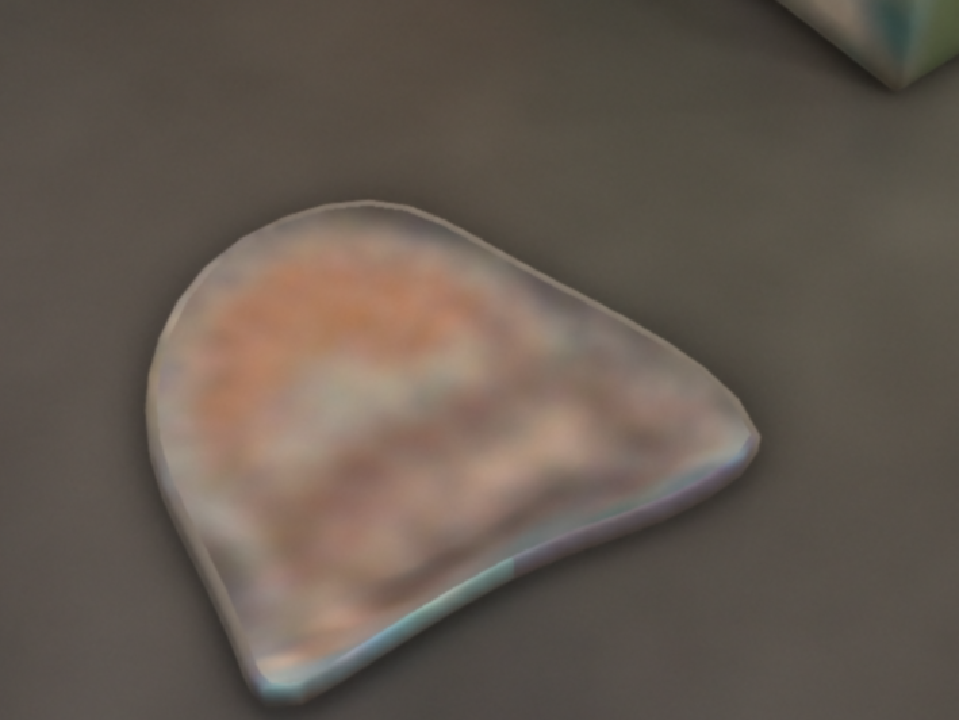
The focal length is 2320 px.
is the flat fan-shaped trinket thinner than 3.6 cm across No.
